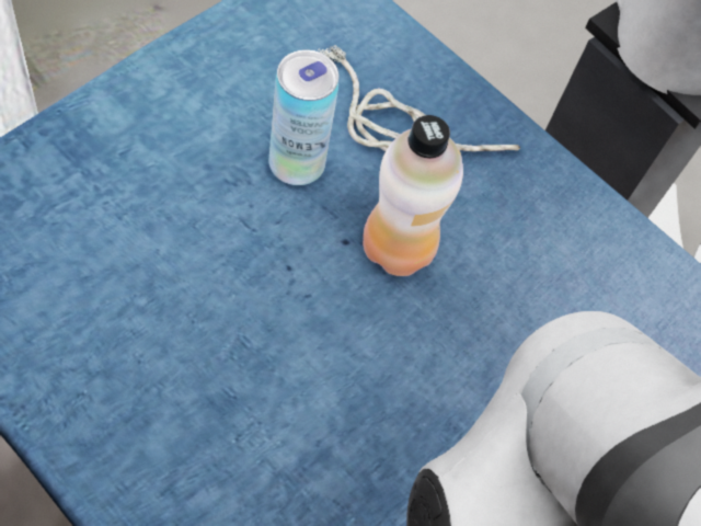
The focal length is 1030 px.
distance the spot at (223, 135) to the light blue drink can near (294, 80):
0.157 m.
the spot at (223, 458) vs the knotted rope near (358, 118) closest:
The spot at (223, 458).
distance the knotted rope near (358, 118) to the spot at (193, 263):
0.227 m.
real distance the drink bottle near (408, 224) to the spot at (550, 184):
0.229 m.
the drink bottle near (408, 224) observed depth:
0.894 m.
